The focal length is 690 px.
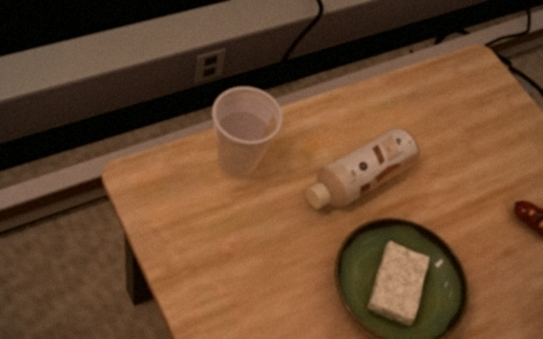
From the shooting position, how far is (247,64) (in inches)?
66.35

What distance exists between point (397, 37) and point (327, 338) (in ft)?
3.690

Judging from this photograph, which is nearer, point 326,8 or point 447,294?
point 447,294

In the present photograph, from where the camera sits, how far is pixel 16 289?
4.592 ft

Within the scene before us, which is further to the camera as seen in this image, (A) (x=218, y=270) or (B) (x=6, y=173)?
(B) (x=6, y=173)

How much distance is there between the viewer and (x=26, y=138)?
4.965 ft

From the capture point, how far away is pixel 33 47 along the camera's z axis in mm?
1458

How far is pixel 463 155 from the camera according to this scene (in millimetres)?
1196

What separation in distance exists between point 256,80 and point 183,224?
76.3 centimetres

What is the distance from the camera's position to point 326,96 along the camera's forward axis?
1.217 meters

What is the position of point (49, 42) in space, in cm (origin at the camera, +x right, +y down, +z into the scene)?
(-47.6, -27.2, 146.8)

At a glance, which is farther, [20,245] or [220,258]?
[20,245]

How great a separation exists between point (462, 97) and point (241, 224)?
504 millimetres

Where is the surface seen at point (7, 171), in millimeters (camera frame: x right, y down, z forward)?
(-592, 4, 1539)

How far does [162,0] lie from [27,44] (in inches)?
12.06

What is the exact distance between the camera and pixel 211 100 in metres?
1.705

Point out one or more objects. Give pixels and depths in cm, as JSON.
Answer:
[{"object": "white bottle", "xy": [344, 174], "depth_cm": 105.2}, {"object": "translucent plastic cup", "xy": [244, 109], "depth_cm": 106.5}, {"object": "mottled rectangular block", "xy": [394, 304], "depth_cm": 97.0}, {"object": "dark red lumpy cylinder", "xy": [524, 207], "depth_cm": 112.4}]

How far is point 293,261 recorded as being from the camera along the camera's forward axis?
103.3 centimetres
